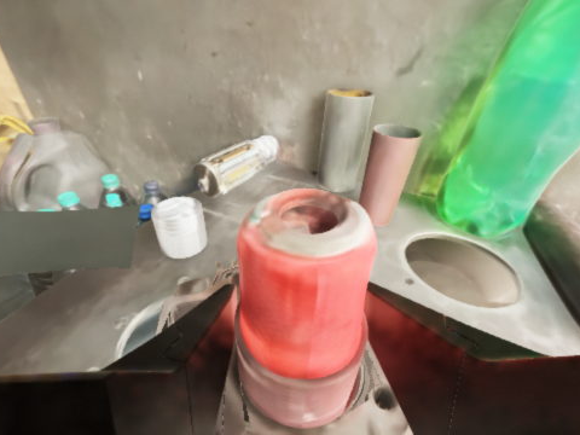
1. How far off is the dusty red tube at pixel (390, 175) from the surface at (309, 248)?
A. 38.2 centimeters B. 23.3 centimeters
B
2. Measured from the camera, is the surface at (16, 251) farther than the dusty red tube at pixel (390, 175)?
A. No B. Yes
A
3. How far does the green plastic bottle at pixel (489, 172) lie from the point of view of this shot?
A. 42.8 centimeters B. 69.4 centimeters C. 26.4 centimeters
C
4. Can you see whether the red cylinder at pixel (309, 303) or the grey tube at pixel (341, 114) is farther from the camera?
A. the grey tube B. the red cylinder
A
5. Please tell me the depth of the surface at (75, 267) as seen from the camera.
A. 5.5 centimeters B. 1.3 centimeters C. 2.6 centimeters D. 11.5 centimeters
D
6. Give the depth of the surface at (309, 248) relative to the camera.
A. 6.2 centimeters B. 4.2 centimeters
A
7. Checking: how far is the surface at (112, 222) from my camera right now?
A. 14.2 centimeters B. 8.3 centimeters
A
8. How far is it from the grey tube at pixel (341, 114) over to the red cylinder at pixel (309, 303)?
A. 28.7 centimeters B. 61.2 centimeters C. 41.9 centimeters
A
